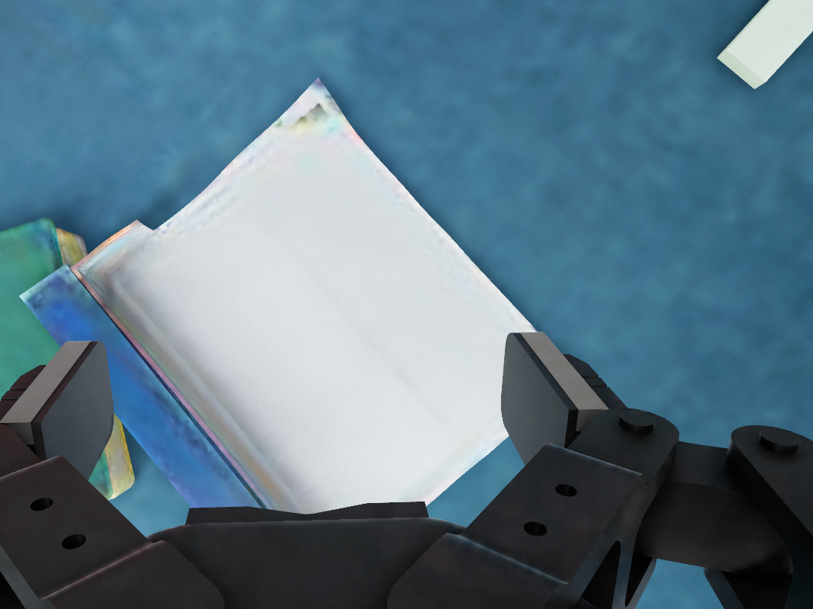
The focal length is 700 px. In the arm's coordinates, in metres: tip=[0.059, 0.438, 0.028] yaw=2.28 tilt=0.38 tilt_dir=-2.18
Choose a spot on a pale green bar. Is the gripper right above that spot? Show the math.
Pale green bar: pixel (760, 35)
Spot straight below the gripper: (340, 345)
Error right in the picture ≈ 0.162 m
Error up in the picture ≈ 0.114 m
Picture right, in the arm's axes = (cos(yaw), sin(yaw)) = (cos(2.28), sin(2.28)) = (-0.651, 0.759)
Picture up, in the arm's axes = (-sin(yaw), cos(yaw)) = (-0.759, -0.651)
Move = error right * picture right + error up * picture up = 0.162 * (-0.651, 0.759) + 0.114 * (-0.759, -0.651) = (-0.192, 0.049) m
Goal = tip + move = (0.059, 0.438) + (-0.192, 0.049) = (-0.133, 0.487) m
Distance to move = sqrt((-0.192)^2 + 0.049^2) = 0.198 m
Lined up (within 0.02 m)? 0.198 >= 0.02, so no
